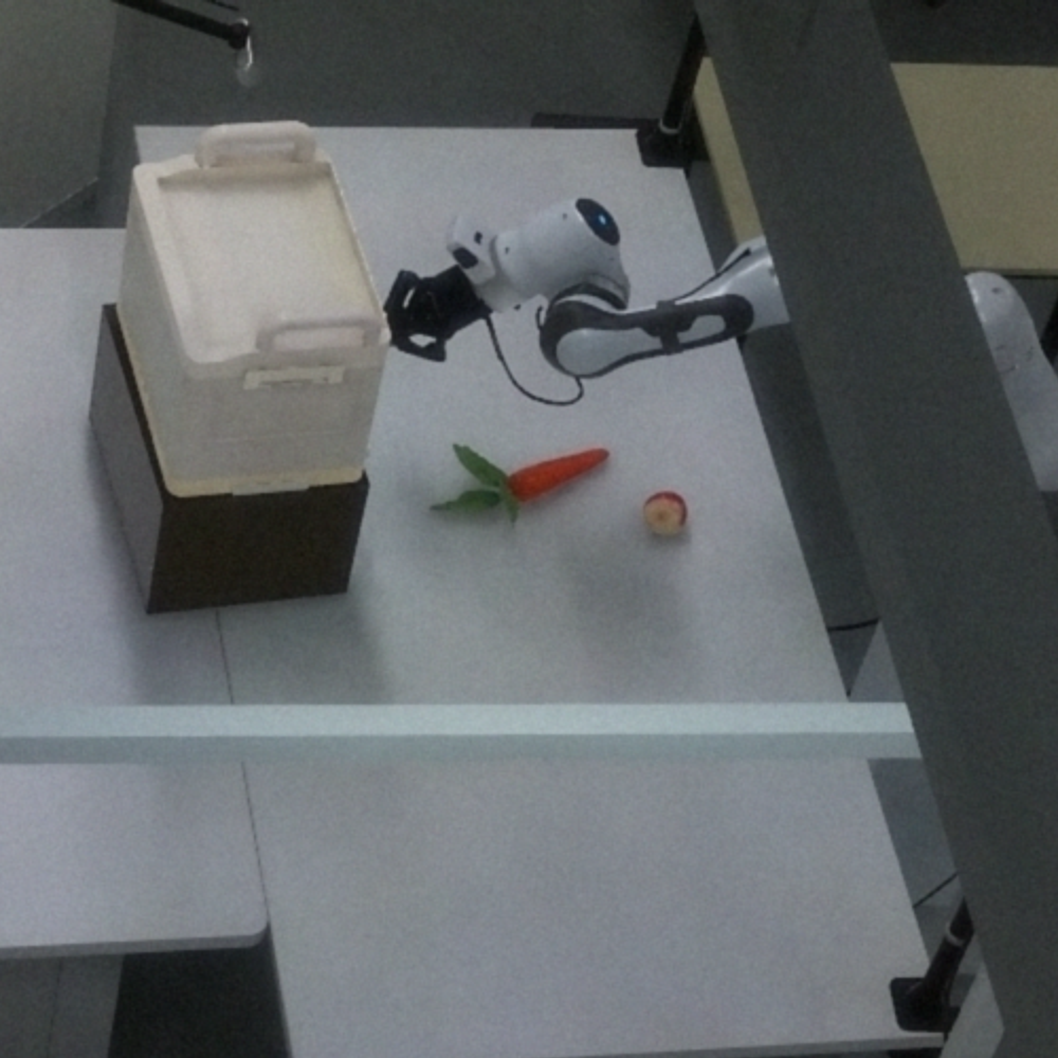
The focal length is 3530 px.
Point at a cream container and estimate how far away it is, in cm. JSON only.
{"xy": [267, 312], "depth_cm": 421.4}
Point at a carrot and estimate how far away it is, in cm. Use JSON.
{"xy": [525, 487], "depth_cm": 464.0}
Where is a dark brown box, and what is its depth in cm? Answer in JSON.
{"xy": [166, 563], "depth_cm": 437.5}
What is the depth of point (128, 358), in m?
4.439
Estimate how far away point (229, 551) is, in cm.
439.0
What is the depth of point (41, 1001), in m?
4.272
